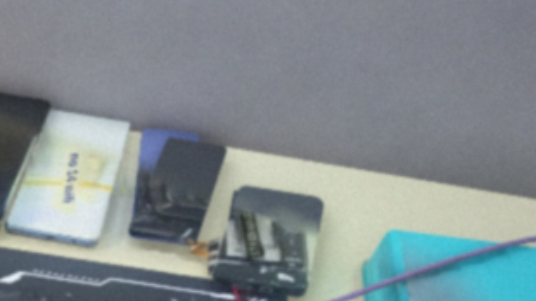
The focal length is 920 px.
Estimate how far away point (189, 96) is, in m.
0.80
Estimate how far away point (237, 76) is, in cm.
78.8
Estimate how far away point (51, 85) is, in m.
0.81
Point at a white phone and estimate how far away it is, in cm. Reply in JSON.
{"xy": [66, 144], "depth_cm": 78.8}
